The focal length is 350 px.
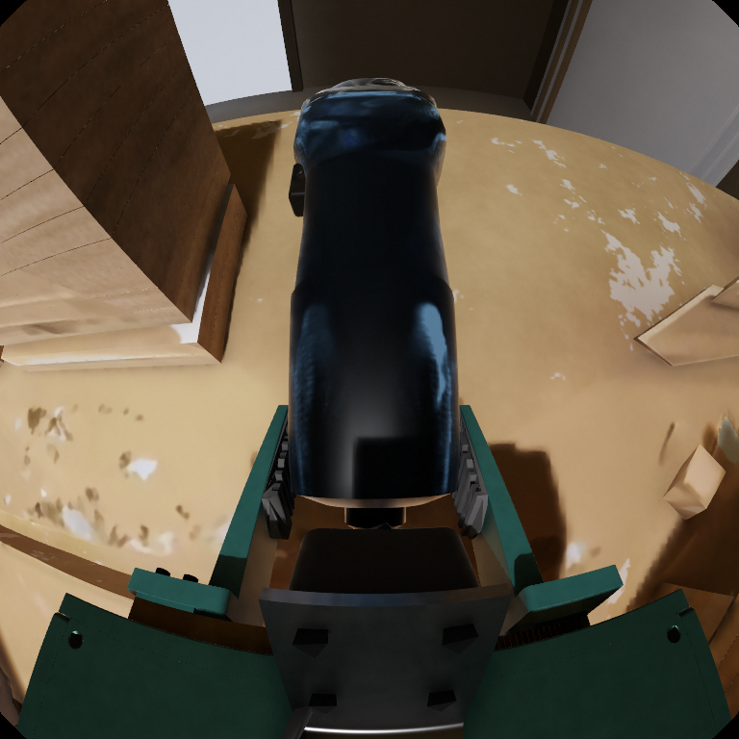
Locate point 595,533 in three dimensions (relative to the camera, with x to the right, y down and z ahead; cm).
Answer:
(13.5, 9.8, 16.1)

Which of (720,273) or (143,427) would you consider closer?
(143,427)

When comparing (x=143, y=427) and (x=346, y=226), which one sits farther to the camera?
(x=143, y=427)

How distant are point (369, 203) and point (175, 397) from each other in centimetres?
15.9

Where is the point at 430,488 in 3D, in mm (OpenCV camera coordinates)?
(18, 34, 95)

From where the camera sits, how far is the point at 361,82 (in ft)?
0.515

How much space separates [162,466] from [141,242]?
0.128 meters

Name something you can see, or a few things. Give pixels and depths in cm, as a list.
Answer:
- stacked block (174, 190): 13.5 cm
- small block (687, 496): 13.7 cm
- stacked slab (86, 226): 8.7 cm
- plank (696, 342): 19.2 cm
- black power sander (379, 377): 9.7 cm

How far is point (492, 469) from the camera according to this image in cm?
10.0

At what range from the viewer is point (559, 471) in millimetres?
174

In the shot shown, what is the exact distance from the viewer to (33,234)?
8.1 cm

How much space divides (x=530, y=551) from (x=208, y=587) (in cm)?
7.8

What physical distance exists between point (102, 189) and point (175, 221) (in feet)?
0.185

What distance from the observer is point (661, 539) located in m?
0.155

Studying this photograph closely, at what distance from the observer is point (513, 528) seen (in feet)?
0.266

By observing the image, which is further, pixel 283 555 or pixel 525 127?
pixel 525 127

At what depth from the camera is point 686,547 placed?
0.496 feet

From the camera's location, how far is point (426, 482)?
0.095 m
